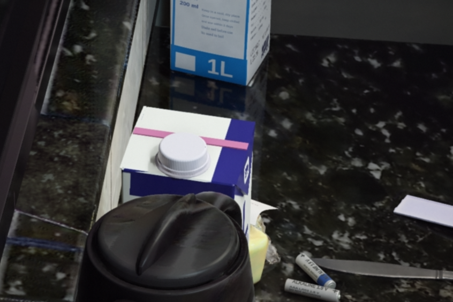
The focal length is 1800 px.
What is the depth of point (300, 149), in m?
1.601
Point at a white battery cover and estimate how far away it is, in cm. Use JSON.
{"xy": [429, 214], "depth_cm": 151.5}
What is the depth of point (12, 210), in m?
1.277
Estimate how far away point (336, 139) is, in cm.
161.4
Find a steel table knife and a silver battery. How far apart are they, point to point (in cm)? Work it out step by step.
Steel table knife: at (414, 273), depth ≈ 145.3 cm
Silver battery: at (301, 287), depth ≈ 142.4 cm
Difference in the image plane ≈ 9.4 cm
Depth difference = 145.3 − 142.4 = 2.9 cm
Straight-line distance = √(difference in the image plane² + depth difference²) = √(9.4² + 2.9²) = 9.8 cm
